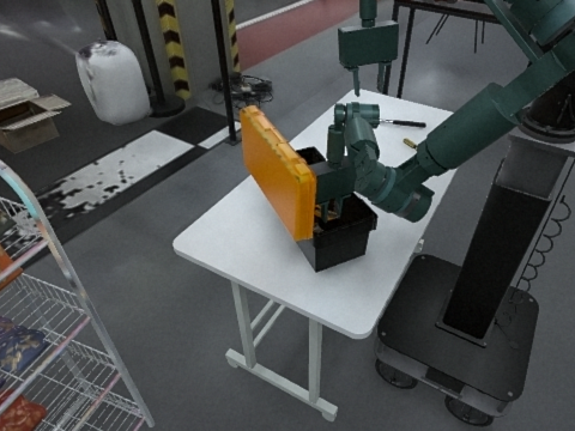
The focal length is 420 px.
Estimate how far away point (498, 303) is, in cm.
123.9
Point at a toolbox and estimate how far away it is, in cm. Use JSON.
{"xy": [273, 157], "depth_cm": 92.8}
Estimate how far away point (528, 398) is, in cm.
161.8
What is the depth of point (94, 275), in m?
1.994
